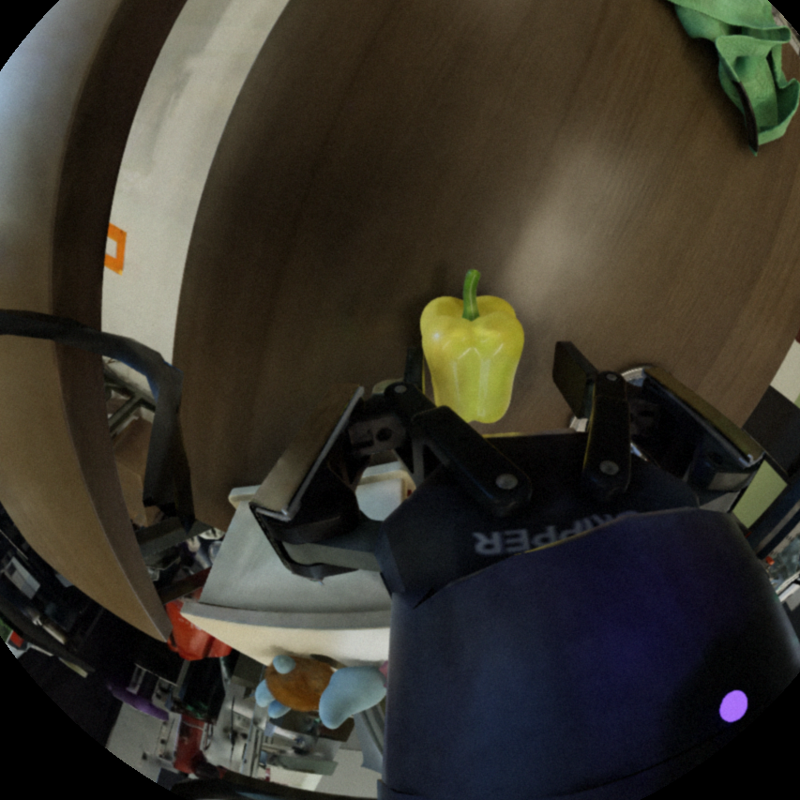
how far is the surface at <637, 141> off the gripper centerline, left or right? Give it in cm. I'd say 8.0 cm to the right.
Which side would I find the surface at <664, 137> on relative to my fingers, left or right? Right, I think.
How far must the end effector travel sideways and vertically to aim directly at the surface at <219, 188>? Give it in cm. Correction is 13.7 cm to the left and 8.8 cm up.
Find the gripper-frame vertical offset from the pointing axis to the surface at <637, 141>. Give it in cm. Move 11.9 cm up.
